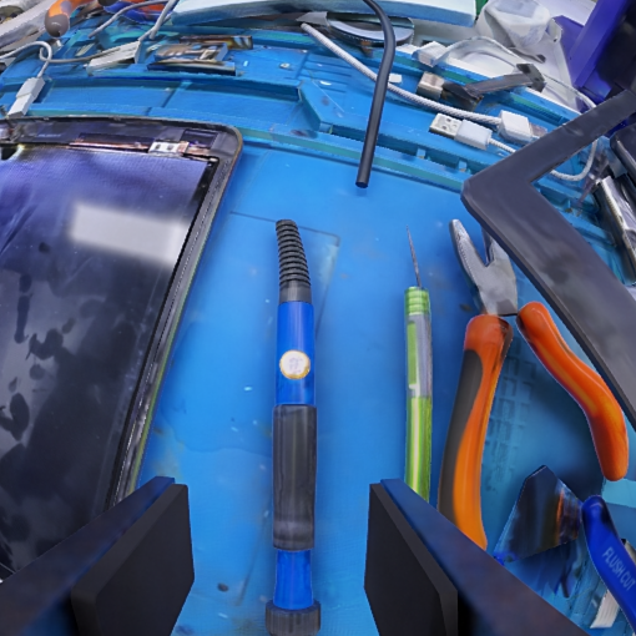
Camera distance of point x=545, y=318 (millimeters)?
approximately 121 millimeters
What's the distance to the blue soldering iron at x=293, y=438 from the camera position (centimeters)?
approximately 11.1 centimeters
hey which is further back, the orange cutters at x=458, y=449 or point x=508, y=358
point x=508, y=358
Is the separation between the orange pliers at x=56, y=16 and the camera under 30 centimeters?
yes
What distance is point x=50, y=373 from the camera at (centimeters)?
approximately 11.7 centimeters
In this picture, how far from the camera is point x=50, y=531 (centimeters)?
approximately 10.0 centimeters
